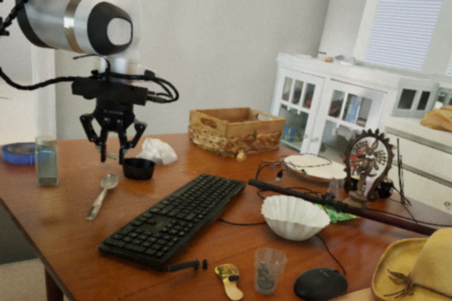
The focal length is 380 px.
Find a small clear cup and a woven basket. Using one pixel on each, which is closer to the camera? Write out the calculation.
Small clear cup: pixel (269, 276), depth ≈ 60.1 cm
Woven basket: pixel (232, 139), depth ≈ 125.6 cm
Depths: 60.1 < 125.6
Answer: small clear cup
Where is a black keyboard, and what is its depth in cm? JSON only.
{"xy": [143, 242], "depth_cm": 66.6}
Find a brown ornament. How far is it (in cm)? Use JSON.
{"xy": [355, 201], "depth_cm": 100.0}
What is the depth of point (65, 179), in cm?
90.9
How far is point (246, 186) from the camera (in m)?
1.058
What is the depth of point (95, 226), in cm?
73.6
